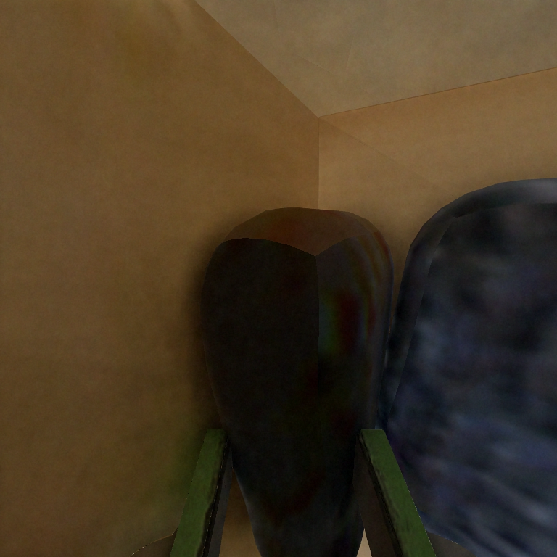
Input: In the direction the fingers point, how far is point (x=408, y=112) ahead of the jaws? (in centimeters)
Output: approx. 8.3 cm
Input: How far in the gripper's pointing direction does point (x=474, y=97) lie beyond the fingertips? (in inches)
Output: approx. 2.8 in
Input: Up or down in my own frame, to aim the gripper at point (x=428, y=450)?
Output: down
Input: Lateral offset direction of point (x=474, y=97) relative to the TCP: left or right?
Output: right
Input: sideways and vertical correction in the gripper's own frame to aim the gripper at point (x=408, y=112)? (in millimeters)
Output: right: 60 mm; up: 121 mm
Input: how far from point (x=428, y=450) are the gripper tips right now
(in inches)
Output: approx. 2.2 in
